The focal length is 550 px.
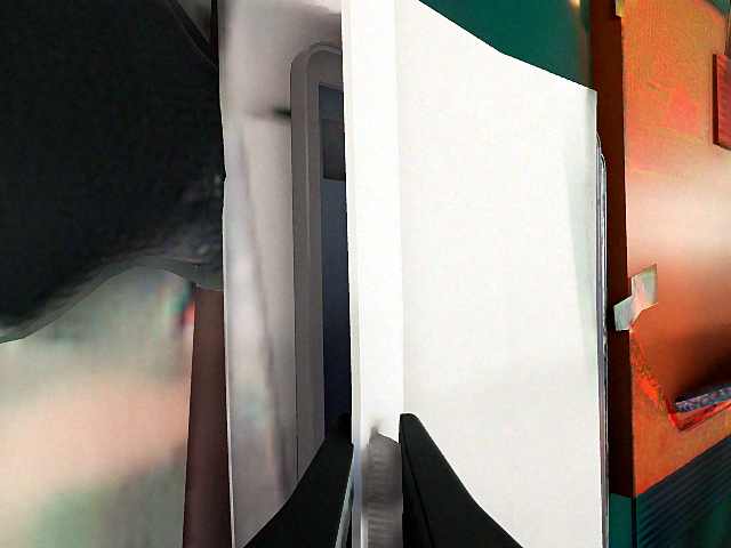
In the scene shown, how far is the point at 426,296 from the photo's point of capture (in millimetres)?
169

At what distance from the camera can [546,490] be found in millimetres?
227

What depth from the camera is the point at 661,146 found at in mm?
309

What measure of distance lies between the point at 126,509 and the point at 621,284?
246 millimetres

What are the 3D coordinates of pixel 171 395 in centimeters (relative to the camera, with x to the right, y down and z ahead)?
(-4.9, 3.1, 14.0)

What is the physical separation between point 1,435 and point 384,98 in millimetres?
111

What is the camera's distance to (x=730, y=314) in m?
0.384

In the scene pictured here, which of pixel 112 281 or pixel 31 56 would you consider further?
pixel 112 281

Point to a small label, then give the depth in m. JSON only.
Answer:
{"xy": [647, 279], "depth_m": 0.291}

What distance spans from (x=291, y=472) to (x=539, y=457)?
115 millimetres

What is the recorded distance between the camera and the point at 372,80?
0.373 ft

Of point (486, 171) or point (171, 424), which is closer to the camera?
point (171, 424)

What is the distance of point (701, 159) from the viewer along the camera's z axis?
349mm

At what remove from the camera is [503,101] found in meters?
0.207

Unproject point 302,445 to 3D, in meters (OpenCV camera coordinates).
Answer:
(-0.017, 0.047, 0.152)

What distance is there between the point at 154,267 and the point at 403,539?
86 mm

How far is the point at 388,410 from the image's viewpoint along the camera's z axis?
0.414ft

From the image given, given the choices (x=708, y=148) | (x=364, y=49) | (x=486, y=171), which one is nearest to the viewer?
(x=364, y=49)
